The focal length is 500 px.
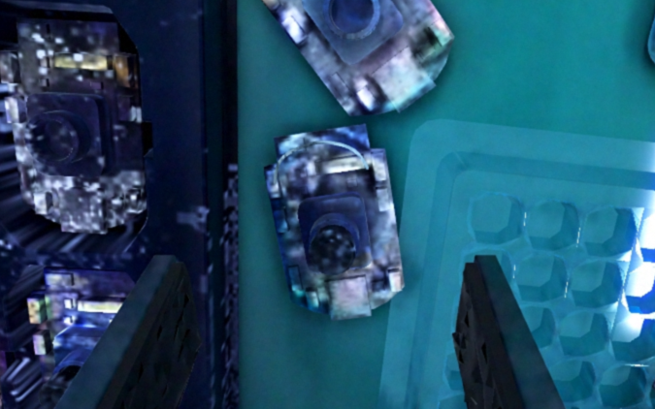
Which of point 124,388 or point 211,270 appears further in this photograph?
point 211,270

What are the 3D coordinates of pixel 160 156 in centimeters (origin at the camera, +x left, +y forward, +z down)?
(4.9, 15.0, -1.5)

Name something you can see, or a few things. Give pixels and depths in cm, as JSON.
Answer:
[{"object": "loose circuit board", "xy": [311, 172], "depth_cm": 16.3}]

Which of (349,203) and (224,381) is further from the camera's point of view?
(224,381)

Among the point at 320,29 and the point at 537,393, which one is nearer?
the point at 537,393

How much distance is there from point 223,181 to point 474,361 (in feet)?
0.350

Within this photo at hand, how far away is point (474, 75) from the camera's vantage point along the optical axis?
0.157 m

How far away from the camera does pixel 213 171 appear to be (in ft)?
0.517

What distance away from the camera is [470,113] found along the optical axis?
161mm

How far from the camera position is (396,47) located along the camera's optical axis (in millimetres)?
149

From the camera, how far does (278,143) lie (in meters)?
0.160

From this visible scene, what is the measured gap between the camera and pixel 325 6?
13.5 centimetres

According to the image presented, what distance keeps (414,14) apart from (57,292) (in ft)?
0.490

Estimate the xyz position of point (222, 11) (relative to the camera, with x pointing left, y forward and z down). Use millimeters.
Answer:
(32, 152, -60)

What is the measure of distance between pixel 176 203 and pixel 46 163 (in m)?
0.038

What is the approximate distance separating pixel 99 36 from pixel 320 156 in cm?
7.5

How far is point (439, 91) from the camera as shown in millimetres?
160

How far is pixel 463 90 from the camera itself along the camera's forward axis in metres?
0.159
